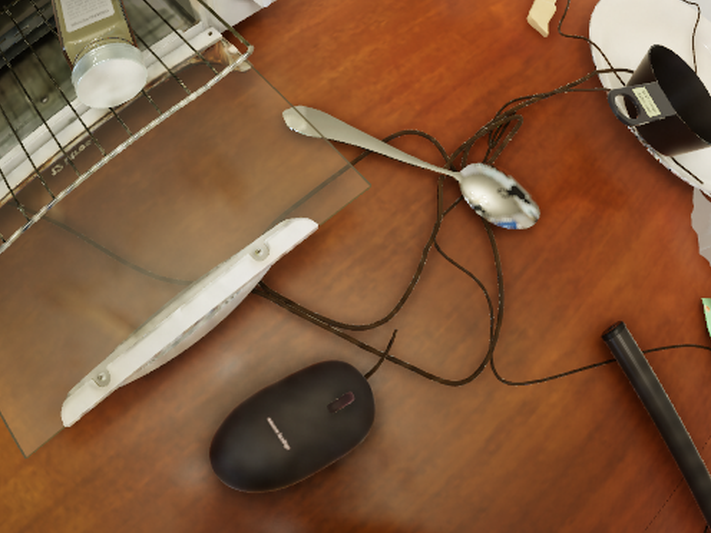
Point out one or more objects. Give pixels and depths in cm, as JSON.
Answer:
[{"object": "black measuring cup", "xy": [671, 86], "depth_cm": 35.6}, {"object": "long black bar", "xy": [621, 347], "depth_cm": 31.9}, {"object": "jar", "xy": [98, 25], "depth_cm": 24.0}, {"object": "black computer mouse", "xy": [281, 443], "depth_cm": 27.0}, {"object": "silver spoon", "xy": [506, 195], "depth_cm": 34.4}]

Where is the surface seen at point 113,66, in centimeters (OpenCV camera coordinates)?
(-12.9, -10.9, 24.2)

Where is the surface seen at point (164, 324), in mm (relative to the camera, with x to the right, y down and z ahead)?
(-109, 33, 277)

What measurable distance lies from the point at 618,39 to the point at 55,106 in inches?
19.20

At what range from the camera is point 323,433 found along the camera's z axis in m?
0.277

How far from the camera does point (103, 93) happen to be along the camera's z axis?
257 millimetres

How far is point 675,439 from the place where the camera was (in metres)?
0.302

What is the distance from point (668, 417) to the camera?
305 millimetres

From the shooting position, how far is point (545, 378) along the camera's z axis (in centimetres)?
32.6

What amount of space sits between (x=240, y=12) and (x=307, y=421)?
29.0cm

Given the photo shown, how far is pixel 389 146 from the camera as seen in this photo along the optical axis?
0.354 m

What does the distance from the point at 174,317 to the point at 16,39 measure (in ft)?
0.870

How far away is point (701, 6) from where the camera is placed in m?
1.192

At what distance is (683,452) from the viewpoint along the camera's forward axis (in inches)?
11.80
